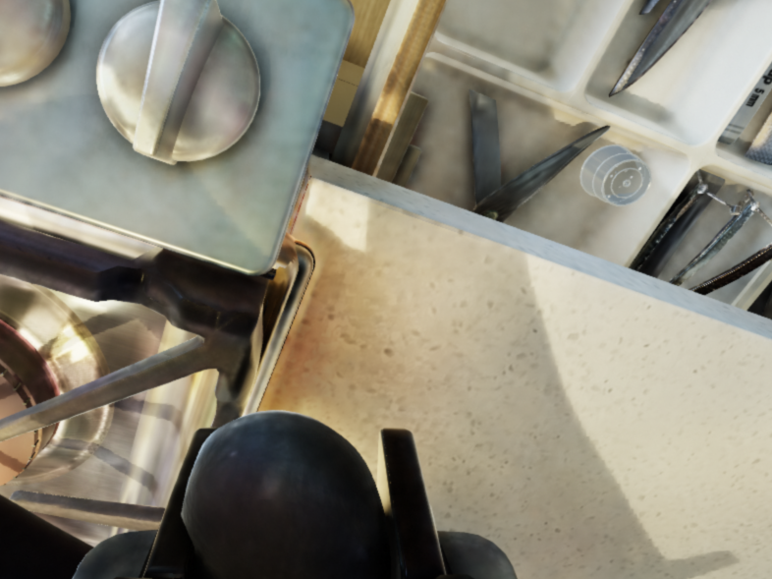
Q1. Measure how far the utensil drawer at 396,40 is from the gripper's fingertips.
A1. approx. 0.229 m

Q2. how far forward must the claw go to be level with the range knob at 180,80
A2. approx. 0.074 m

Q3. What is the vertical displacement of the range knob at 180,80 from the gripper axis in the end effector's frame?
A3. up 0.079 m

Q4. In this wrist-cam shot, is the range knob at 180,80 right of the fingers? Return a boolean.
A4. false

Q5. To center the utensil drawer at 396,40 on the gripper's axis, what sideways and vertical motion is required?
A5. right 0.042 m / up 0.095 m

